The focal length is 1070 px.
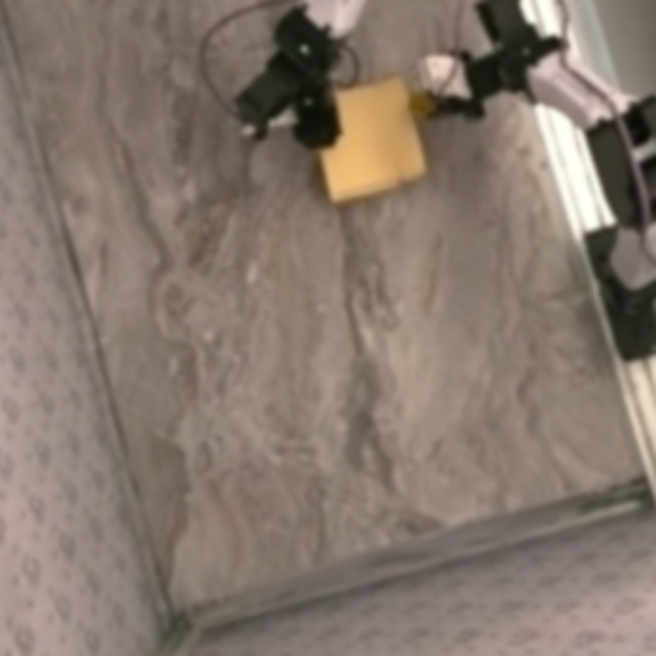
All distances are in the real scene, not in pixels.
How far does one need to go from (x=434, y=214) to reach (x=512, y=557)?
50.6 centimetres

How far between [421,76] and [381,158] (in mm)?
179

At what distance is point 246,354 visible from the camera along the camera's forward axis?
1588mm

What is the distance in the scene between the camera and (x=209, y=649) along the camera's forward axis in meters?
1.537

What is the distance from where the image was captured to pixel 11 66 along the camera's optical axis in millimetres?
1618

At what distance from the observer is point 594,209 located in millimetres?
1576

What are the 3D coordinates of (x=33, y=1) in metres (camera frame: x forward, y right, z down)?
(1.612, -0.445, -0.496)

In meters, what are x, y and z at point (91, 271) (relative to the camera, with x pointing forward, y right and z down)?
(1.602, -0.351, -0.086)

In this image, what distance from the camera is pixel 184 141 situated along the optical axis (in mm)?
1598

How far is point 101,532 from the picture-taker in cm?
144.7

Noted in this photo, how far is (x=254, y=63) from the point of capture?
159.4 centimetres

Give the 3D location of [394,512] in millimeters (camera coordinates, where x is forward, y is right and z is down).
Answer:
(1574, 98, 266)

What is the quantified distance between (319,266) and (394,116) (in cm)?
24.6

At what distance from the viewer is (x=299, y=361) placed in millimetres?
1584

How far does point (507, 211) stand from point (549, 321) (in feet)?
0.570

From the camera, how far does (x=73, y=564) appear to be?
4.289ft
